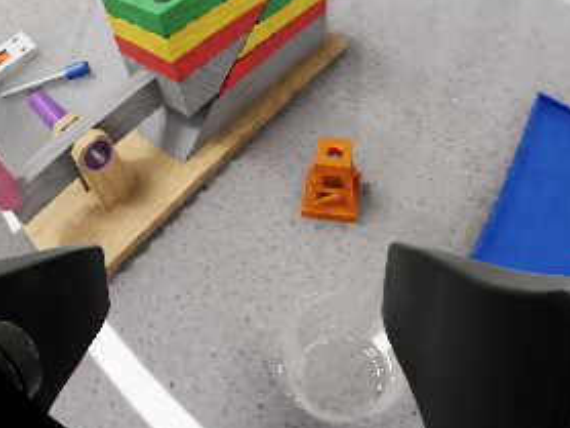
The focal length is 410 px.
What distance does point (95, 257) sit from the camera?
0.095 m

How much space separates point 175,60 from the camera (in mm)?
182

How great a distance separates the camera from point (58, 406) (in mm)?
169

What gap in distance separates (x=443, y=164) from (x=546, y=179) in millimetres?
69

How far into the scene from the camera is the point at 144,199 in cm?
22.2

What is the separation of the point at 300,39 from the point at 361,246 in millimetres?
151

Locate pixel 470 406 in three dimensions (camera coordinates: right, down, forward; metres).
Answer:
(0.028, 0.030, 0.053)

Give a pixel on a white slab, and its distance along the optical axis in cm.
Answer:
(11,50), 32.1 cm

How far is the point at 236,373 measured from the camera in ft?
0.590

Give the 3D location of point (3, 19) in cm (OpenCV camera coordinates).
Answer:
(-36.7, -23.3, 38.7)

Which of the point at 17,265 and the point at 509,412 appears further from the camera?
the point at 17,265

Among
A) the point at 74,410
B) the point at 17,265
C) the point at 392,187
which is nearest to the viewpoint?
the point at 17,265

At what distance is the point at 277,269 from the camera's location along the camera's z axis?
0.207 meters

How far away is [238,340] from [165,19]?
0.154 metres

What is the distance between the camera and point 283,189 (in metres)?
0.232

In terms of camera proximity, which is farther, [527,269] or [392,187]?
[392,187]

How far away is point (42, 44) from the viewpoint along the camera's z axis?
1.115 ft

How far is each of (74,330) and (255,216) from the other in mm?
145
